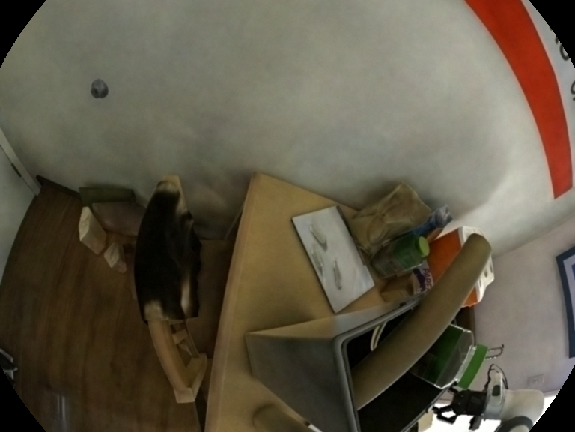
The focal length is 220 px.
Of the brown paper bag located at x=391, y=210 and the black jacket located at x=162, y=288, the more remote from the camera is the brown paper bag.
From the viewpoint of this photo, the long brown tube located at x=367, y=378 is 177 millimeters away.
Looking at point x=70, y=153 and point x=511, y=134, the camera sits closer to point x=511, y=134.
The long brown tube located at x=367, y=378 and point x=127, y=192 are 1020 millimeters apart.
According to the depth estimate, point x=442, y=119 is 404 millimeters from the camera.
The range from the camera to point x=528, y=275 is 774 millimeters.
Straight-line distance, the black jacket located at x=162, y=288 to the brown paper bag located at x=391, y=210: 606 millimeters.
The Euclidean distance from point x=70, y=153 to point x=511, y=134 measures 1570 millimeters.
